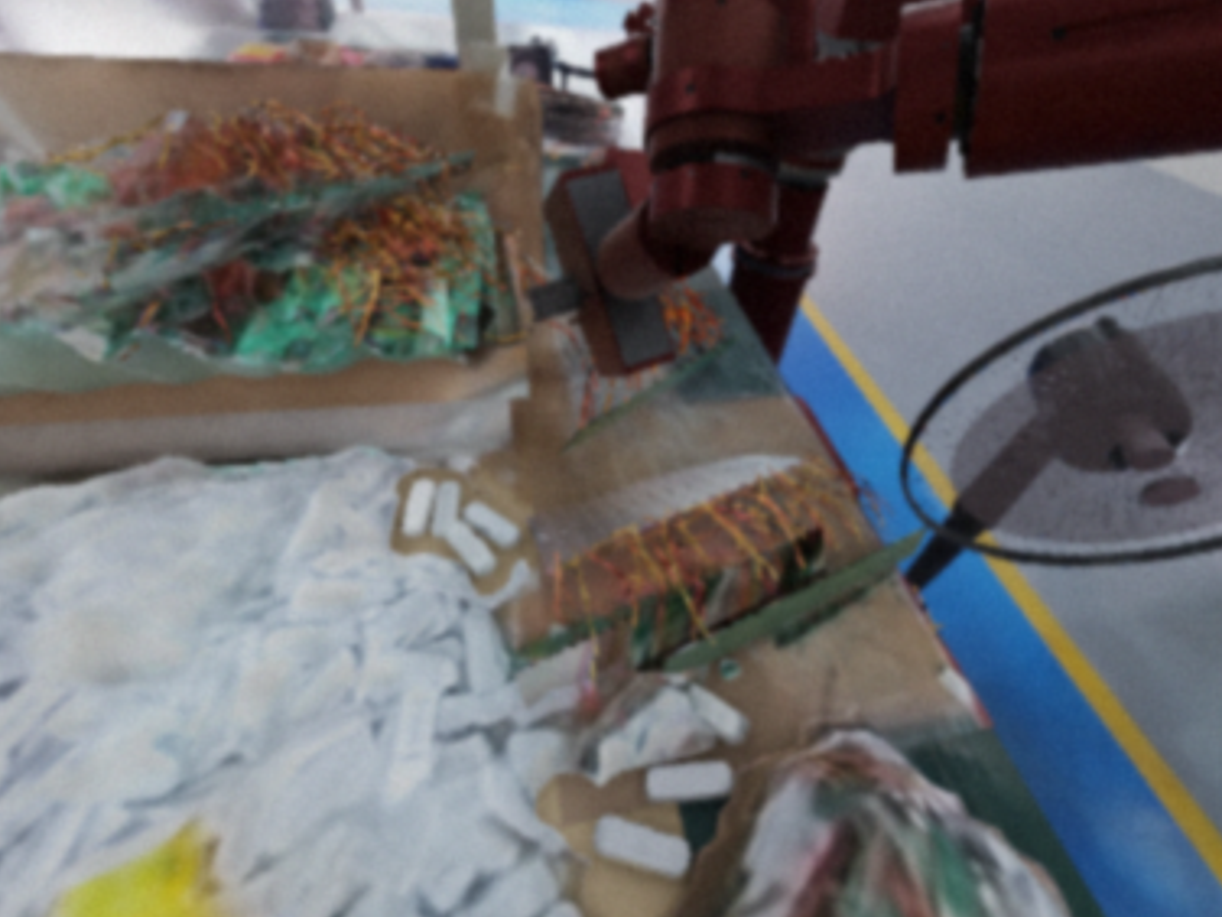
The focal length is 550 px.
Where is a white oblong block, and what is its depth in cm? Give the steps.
Position in the image: (703, 775)
Opposite edges: (643, 785), (734, 778)
Apparent size = sqrt((734 - 643)^2 + (785 - 778)^2) = 91 px
Real size ≈ 5.8 cm
Distance from the camera = focal length * real size / apparent size = 550 * 5.8 / 91 = 35.1 cm
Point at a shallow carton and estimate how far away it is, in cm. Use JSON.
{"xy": [443, 430], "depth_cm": 52.9}
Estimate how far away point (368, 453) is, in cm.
48.4
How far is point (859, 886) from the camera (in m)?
0.238
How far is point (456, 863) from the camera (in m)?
0.301
